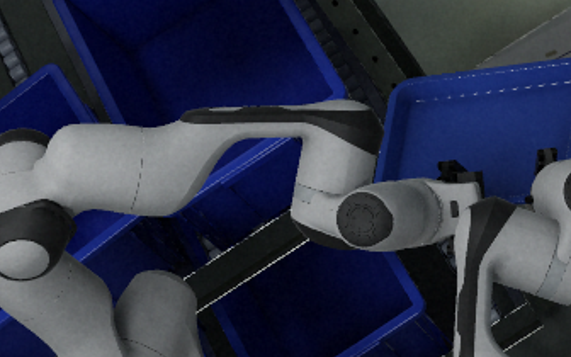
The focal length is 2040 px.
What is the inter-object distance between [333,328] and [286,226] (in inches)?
22.37

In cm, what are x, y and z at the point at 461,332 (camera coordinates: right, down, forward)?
(20.7, 18.1, 240.6)

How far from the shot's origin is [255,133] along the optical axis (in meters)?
2.55

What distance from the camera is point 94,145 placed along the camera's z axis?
249.7cm

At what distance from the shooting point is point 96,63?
11.046ft

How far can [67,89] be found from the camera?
11.044 feet

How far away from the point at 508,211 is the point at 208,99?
1.14 meters

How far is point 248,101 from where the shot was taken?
3477mm

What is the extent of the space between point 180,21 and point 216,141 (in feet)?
3.64

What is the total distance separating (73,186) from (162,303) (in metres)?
0.32

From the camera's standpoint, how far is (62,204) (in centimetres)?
251.4

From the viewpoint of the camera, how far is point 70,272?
264.7 cm

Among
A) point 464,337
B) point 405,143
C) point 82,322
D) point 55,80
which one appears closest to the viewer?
point 464,337

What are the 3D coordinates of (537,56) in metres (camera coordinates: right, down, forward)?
(0.432, -0.208, 3.489)

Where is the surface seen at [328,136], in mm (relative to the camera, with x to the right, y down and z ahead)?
(54, -52, 2561)

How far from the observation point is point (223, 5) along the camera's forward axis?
3589 millimetres

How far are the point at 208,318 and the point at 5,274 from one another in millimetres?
1803

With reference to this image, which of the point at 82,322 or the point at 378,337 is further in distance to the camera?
the point at 378,337

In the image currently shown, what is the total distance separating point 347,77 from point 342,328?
1.811 feet

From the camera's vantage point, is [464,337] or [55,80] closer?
[464,337]

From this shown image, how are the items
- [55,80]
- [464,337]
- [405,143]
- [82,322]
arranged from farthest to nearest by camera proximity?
[55,80], [405,143], [82,322], [464,337]

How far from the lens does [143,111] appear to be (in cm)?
344.5
